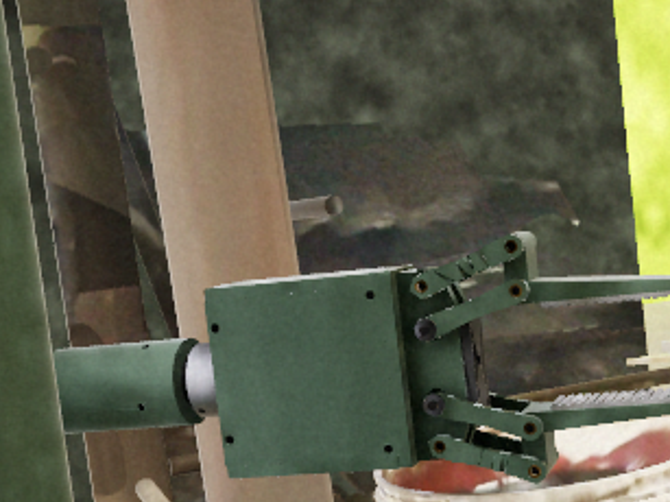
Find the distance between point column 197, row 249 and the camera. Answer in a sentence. The camera is 80.0 centimetres from point column 197, row 249.
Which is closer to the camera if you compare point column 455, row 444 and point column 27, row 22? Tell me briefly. Should be point column 455, row 444.
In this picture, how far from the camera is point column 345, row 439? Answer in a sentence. The depth is 59.0 centimetres.
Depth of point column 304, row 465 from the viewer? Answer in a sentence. Its depth is about 59.8 centimetres.
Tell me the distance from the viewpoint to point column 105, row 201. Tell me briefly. 173.0 centimetres, roughly.
